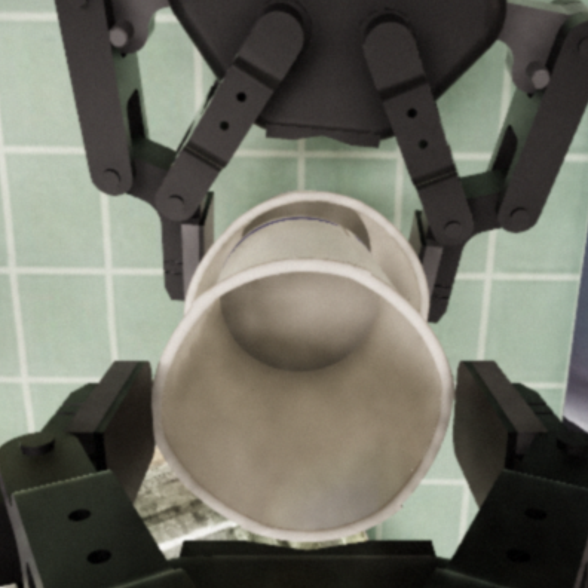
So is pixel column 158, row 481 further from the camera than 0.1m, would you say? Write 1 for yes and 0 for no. 1
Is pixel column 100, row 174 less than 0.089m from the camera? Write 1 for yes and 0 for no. 0
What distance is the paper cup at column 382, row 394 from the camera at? 0.198m
